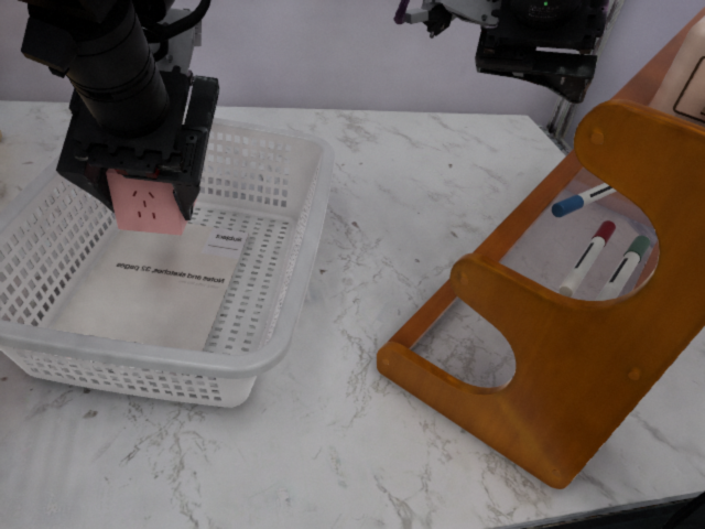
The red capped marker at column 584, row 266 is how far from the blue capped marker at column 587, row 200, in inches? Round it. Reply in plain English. Measured point to point, the blue capped marker at column 587, row 200 and the red capped marker at column 584, row 266 are 4in apart.
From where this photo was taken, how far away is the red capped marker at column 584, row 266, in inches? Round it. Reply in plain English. The distance from the camera to the red capped marker at column 584, row 266 is 16in.
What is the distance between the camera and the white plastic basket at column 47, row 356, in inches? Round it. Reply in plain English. From the viewpoint of this photo, the white plastic basket at column 47, row 356 is 16in away.
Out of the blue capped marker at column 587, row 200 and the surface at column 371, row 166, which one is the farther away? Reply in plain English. When the blue capped marker at column 587, row 200 and the surface at column 371, row 166 are compared by camera distance, the farther is the surface at column 371, row 166.
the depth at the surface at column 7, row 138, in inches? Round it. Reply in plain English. The estimated depth of the surface at column 7, row 138 from the camera is 29in.
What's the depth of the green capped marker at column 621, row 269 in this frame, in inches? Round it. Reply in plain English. The green capped marker at column 621, row 269 is at a depth of 16in.
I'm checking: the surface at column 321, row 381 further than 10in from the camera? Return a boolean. True
